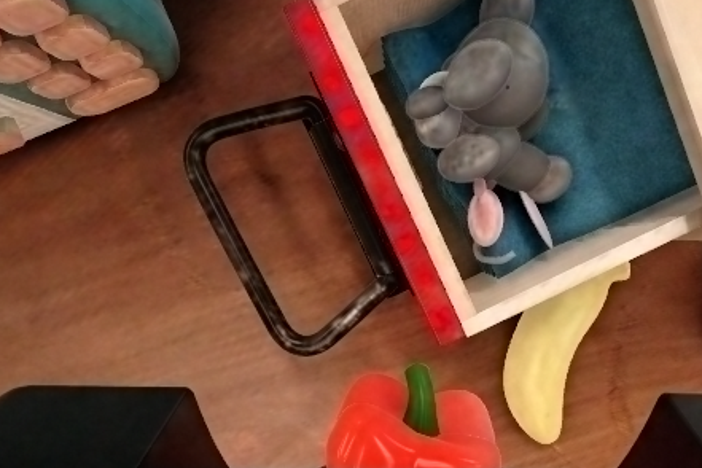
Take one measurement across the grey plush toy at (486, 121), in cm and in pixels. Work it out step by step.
Actual span ≈ 4.6 cm
Edge pixels: (418, 137), (548, 108)
Apparent span = √((548 - 418)² + (137 - 108)²) = 133 px
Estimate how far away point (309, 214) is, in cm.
24.3
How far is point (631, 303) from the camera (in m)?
0.249
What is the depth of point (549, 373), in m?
0.224
